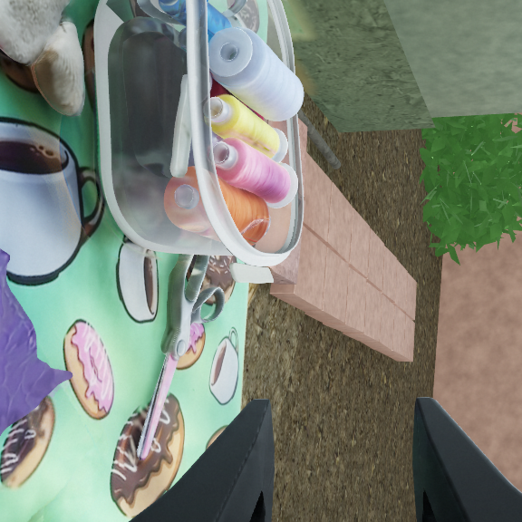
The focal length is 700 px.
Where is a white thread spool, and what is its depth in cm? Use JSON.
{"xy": [243, 53], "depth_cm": 32.4}
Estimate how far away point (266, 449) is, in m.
0.11
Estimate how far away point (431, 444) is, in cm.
9.3
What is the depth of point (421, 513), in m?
0.10
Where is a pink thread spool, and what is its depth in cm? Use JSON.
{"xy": [277, 186], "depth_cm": 35.3}
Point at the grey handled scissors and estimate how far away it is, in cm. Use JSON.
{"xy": [182, 305], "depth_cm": 38.2}
